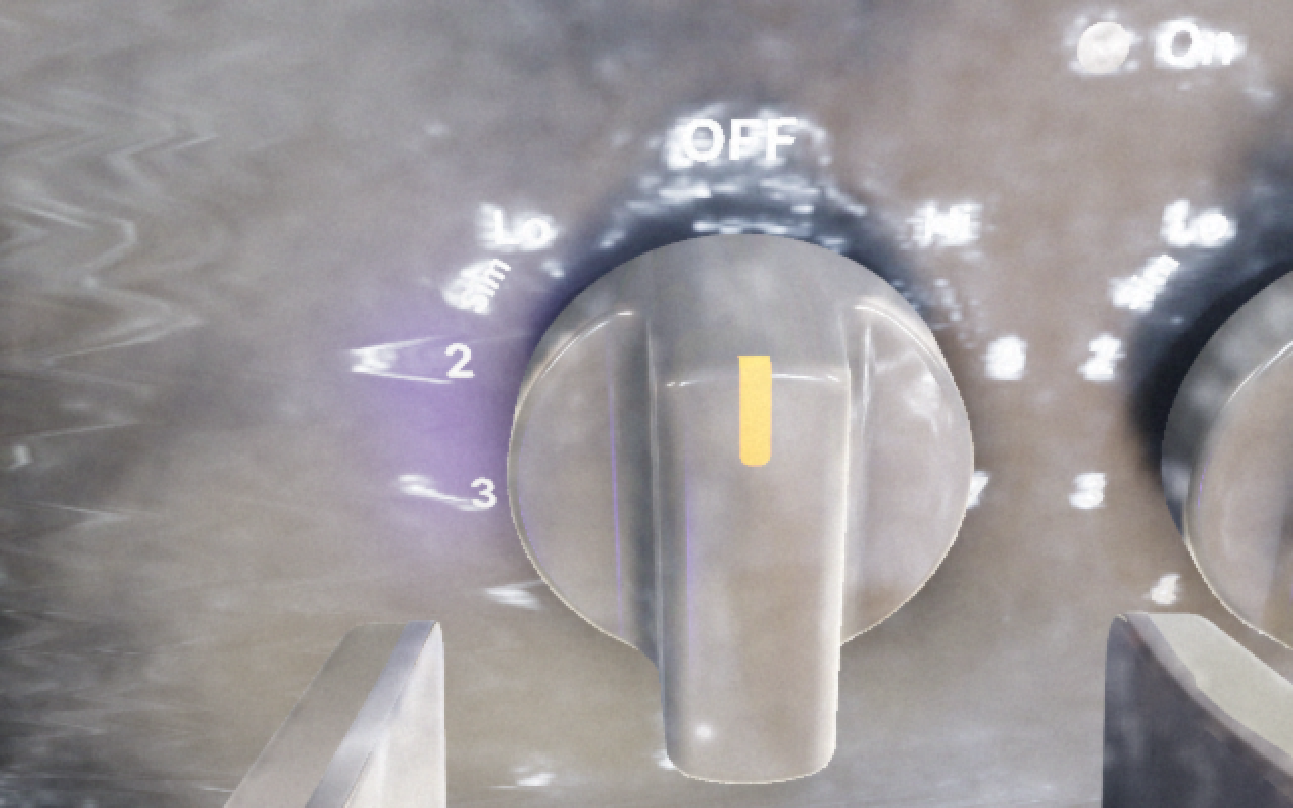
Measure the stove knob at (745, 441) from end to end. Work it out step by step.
Actual span ≈ 5.0 cm
Opposite edges: (630, 646), (850, 258)
Span in pixels = sqrt((850 - 630)^2 + (646 - 258)^2) = 446 px
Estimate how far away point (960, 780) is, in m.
0.199
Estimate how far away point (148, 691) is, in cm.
19.2
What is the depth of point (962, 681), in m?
0.190
